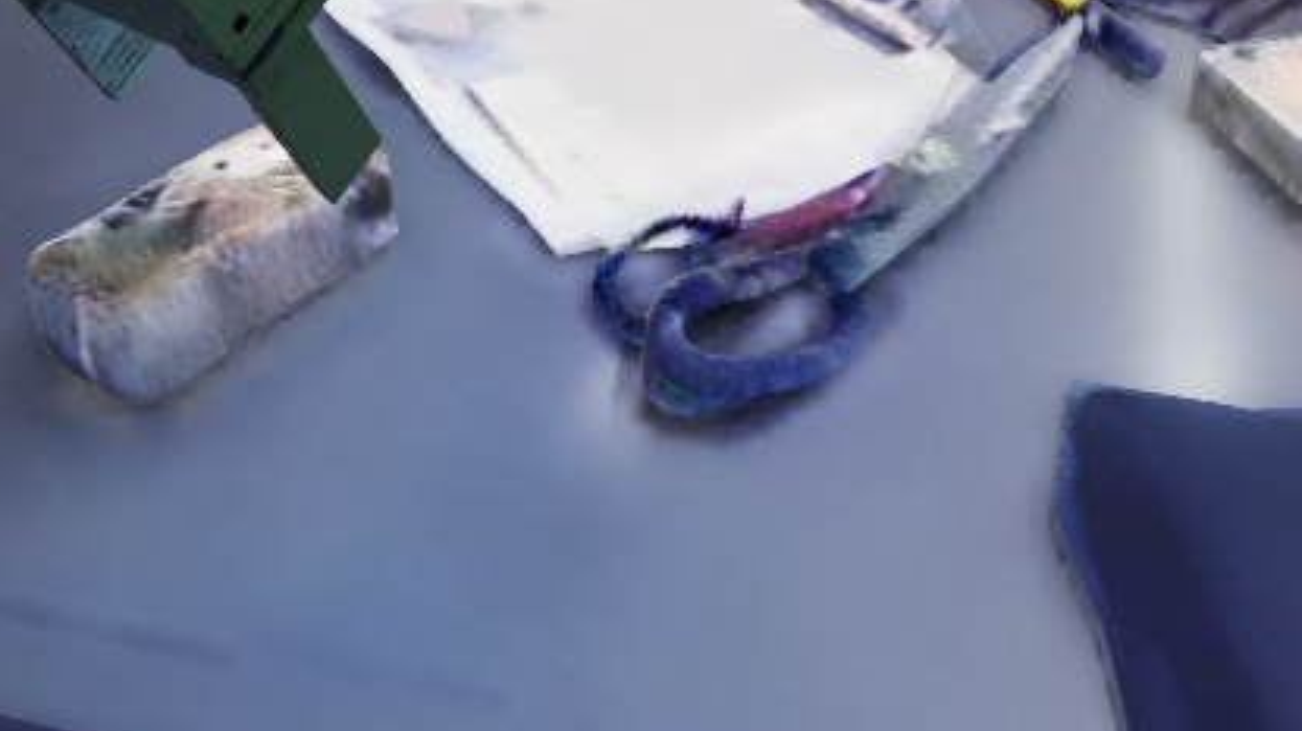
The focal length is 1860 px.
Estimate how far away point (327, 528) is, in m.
0.528
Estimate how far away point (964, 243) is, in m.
0.644
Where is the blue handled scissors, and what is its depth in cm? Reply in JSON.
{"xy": [930, 183], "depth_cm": 64.4}
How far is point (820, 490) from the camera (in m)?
0.541
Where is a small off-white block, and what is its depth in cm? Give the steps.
Pixel: (180, 302)
Edges: (47, 352), (385, 157)
Span in pixels = √((385 - 47)² + (352 - 157)²) = 390 px
Actual span ≈ 12.6 cm
Depth = focal length · actual span / span in pixels = 1860 · 12.6 / 390 = 60.1 cm
